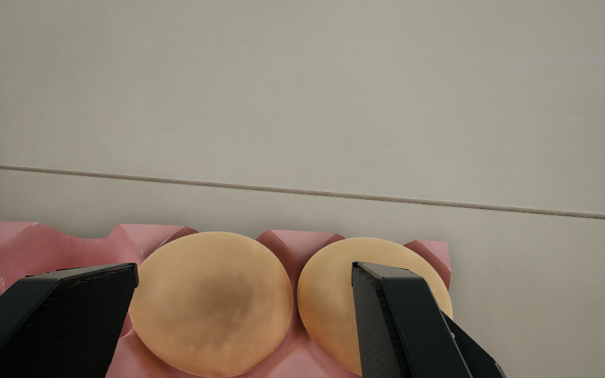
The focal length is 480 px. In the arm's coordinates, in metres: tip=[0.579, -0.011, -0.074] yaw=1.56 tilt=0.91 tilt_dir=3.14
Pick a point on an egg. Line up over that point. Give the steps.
Egg: at (214, 324)
Spot straight below the gripper: (253, 300)
Error right in the image ≈ -0.009 m
Error up in the image ≈ -0.006 m
Image right, in the arm's axes = (cos(yaw), sin(yaw)) = (cos(1.56), sin(1.56)) = (0.011, 1.000)
Image up, in the arm's axes = (-sin(yaw), cos(yaw)) = (-1.000, 0.011)
Move = error right × image right + error up × image up = -0.009 × (0.011, 1.000) + (-0.006) × (-1.000, 0.011) = (0.006, -0.009) m
Target = tip + move = (0.579, -0.011) + (0.006, -0.009) = (0.585, -0.020) m
Length of the move = √(0.006² + (-0.009)²) = 0.011 m
Lined up before moving (within 0.02 m)? 0.011 < 0.02, so yes
